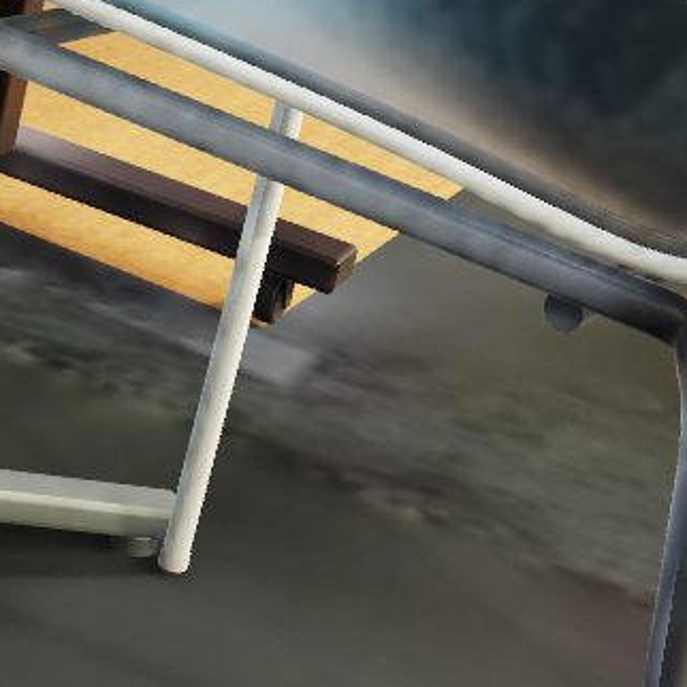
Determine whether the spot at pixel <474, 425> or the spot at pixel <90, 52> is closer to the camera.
the spot at pixel <474, 425>
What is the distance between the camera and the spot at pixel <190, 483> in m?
1.39 meters
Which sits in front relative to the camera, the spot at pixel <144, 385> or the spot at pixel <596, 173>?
the spot at pixel <596, 173>
